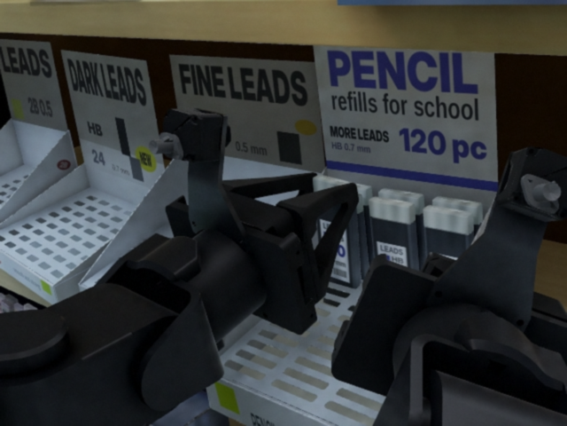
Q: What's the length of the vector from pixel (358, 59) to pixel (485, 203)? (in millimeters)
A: 123 mm
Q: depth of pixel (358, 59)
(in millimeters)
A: 509 mm
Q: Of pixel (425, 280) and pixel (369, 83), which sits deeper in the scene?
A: pixel (369, 83)
